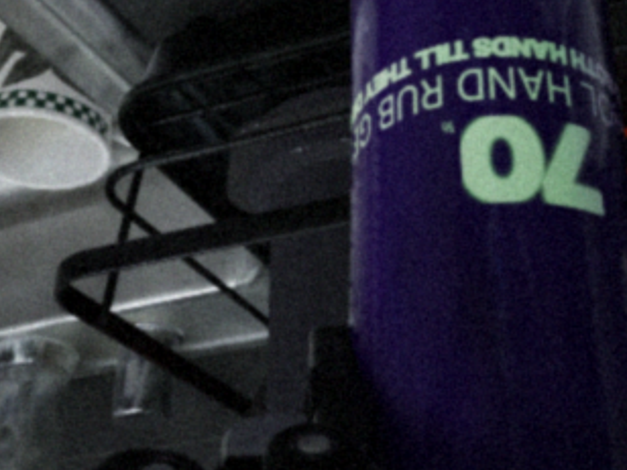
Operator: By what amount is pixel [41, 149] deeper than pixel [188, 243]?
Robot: about 29.4 cm
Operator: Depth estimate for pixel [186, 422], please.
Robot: about 79.3 cm
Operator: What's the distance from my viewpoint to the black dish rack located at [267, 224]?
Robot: about 29.4 cm
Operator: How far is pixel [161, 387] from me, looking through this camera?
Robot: about 66.2 cm
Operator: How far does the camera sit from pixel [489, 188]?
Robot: about 14.2 cm
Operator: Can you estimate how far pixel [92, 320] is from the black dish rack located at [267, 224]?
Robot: about 9.4 cm
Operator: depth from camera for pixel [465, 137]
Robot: about 14.7 cm
